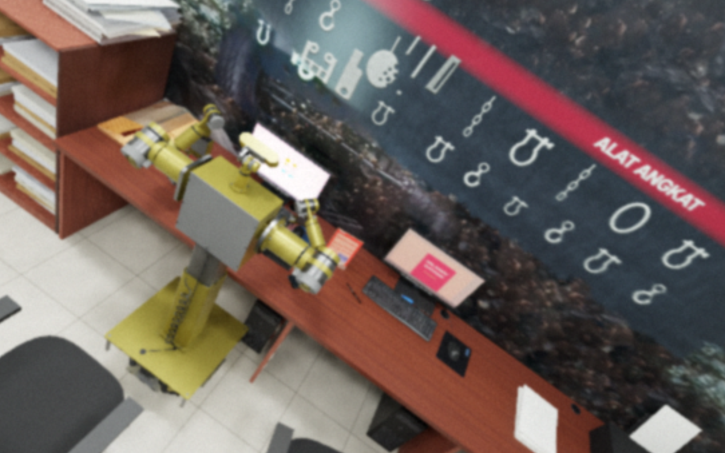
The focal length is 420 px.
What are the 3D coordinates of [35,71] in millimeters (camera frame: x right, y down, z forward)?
(-1513, -717, 1864)

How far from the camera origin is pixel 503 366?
2.357m

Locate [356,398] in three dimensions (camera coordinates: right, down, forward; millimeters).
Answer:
(-41, 1097, 2631)

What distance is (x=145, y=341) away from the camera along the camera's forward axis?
77.08 inches

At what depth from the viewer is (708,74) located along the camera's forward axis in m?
1.575

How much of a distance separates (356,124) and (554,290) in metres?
1.341

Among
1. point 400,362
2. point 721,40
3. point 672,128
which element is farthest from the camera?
point 400,362

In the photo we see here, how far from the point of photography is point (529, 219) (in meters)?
2.074

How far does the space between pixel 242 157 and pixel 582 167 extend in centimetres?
144.5

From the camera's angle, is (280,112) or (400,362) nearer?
(400,362)

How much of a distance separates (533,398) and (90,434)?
2.019 meters

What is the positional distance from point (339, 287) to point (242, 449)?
97.3cm

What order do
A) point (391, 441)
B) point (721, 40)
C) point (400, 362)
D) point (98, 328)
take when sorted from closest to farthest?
point (721, 40), point (400, 362), point (98, 328), point (391, 441)

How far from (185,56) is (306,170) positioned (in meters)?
0.962

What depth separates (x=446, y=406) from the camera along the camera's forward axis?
1974 millimetres

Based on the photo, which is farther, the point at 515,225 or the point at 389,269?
the point at 389,269

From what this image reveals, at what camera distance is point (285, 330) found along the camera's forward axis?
2.021m

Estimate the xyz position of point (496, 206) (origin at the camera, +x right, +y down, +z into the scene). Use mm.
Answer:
(662, -98, 2099)

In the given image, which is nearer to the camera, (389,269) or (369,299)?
(369,299)

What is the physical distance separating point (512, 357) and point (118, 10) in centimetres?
271.9

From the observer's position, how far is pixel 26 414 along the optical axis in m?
1.403

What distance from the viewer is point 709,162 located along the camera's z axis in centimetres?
170.3

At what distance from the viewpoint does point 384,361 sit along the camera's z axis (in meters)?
1.981
